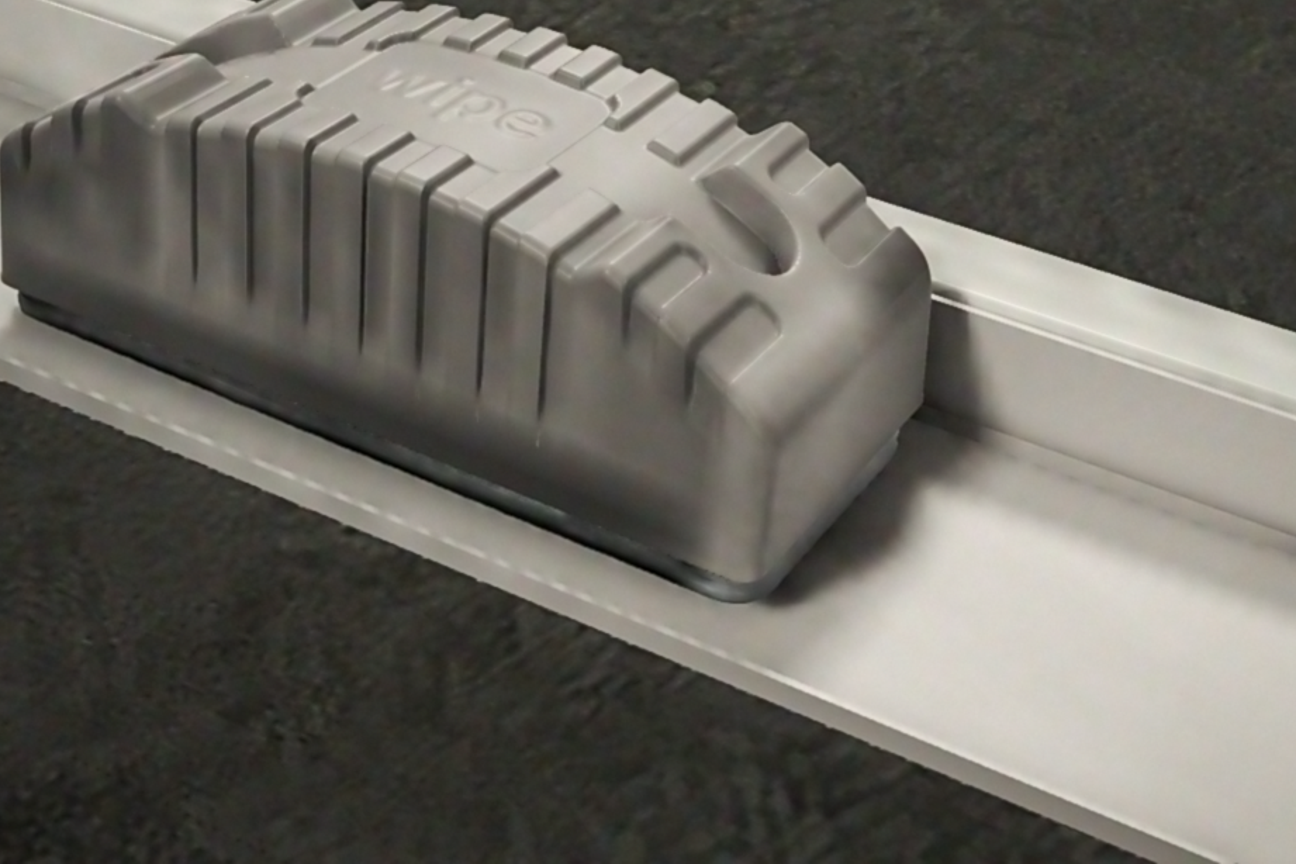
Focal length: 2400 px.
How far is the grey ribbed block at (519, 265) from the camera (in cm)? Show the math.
Real span ≈ 13.1 cm
Opposite edges: (90, 89), (903, 423)
Span in the image = √((903 − 90)² + (423 − 89)²) = 879 px
Distance from the camera = focal length × real span / span in the image = 2400 × 13.1 / 879 = 35.8 cm
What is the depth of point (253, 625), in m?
1.343
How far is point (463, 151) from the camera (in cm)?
34.8
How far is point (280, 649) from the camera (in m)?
1.326
